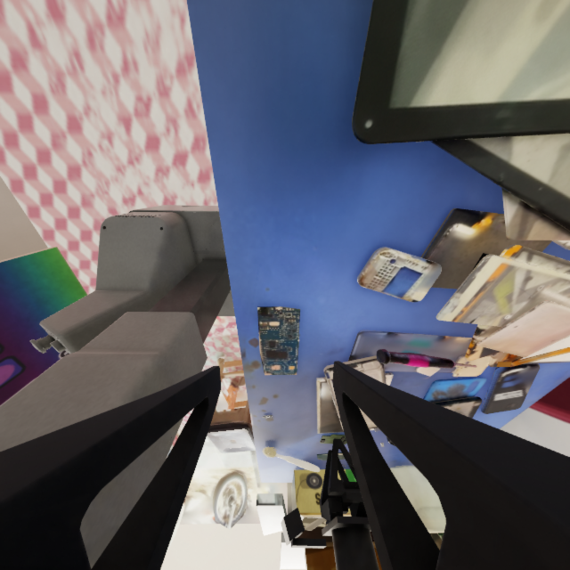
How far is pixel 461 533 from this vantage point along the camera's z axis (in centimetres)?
2.8

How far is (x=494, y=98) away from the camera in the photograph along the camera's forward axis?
0.292 ft

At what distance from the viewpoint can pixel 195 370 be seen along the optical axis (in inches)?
16.28

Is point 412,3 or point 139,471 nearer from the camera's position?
point 412,3

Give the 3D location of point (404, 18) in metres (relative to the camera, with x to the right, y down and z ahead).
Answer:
(0.052, -0.116, 0.076)

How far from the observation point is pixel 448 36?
0.259ft

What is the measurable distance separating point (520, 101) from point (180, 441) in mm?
223

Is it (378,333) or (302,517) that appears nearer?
(378,333)

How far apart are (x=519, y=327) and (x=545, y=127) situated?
6.47 inches

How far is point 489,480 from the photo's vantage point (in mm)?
24

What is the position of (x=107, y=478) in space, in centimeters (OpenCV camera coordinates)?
(-3.6, 3.9, 3.6)

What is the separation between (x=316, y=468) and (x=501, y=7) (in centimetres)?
67.0

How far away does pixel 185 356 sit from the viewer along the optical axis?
37.1cm

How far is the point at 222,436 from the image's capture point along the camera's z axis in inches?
43.17

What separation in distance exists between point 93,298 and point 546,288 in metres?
0.854

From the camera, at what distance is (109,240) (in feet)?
1.829

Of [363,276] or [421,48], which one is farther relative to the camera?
[363,276]
